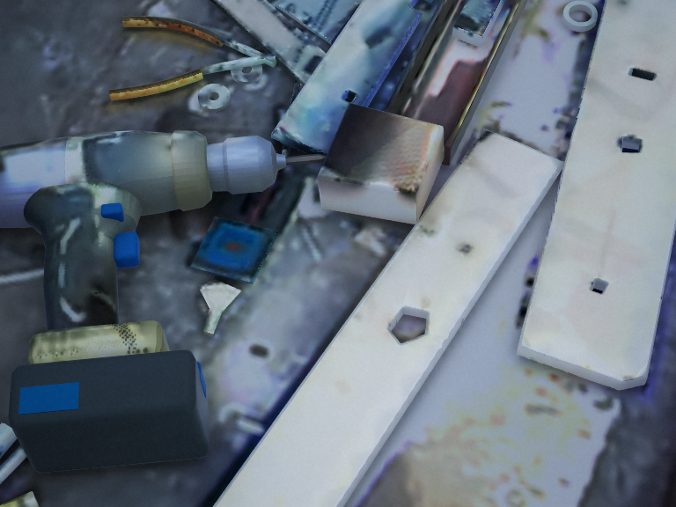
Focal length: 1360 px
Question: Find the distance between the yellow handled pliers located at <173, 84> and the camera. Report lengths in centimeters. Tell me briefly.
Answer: Roughly 100.8 centimetres.

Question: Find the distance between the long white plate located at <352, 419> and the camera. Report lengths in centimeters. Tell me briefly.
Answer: Roughly 85.5 centimetres.

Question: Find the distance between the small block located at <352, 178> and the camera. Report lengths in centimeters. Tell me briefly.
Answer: Roughly 91.5 centimetres.

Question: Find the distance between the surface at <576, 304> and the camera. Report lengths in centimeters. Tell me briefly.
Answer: Roughly 89.1 centimetres.

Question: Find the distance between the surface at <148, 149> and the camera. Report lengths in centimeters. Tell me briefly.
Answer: Roughly 91.7 centimetres.

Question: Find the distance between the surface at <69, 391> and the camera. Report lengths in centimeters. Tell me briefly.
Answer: Roughly 80.1 centimetres.

